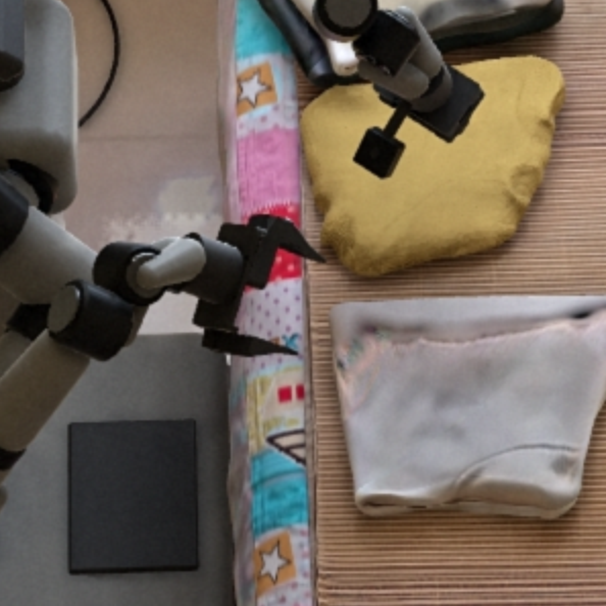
A straight line from the dark slate-blue folded garment at pixel (311, 60) to the light grey folded garment at pixel (445, 398) would be 0.45 m long.
The distance between the lens and point (545, 347) is 4.38 m.
The camera is separated from the light grey folded garment at pixel (445, 398) by 4.36 m.
